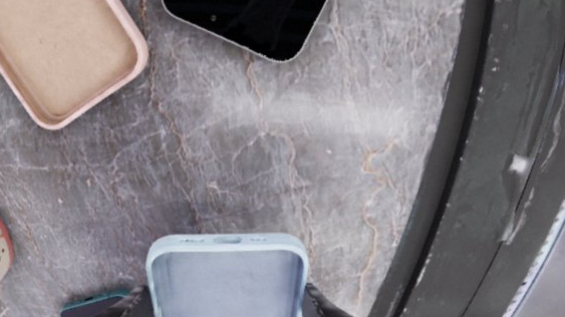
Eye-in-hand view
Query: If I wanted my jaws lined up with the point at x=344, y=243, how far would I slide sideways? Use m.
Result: 0.073 metres right
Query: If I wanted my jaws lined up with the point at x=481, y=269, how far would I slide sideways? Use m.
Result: 0.192 metres right
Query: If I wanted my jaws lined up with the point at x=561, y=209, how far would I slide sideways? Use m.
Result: 0.264 metres right
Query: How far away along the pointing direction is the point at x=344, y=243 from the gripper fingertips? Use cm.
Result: 4.9 centimetres
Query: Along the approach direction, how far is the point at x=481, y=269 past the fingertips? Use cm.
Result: 6.0 centimetres
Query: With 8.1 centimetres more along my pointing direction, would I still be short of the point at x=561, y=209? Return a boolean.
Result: false
